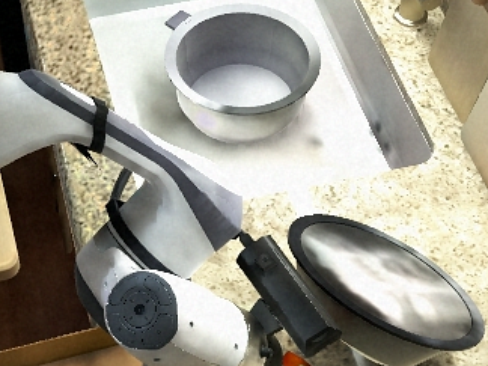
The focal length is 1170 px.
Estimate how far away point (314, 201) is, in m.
1.531
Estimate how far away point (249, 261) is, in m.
1.191
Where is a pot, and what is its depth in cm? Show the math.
Pixel: (214, 57)
Opposite edges: (167, 73), (319, 73)
Size in pixels = 319 - 167 = 152 px
Physical size ~ 22.6 cm
Distance = focal length * physical size / size in pixels = 1170 * 22.6 / 152 = 174.0 cm
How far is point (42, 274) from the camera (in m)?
2.503
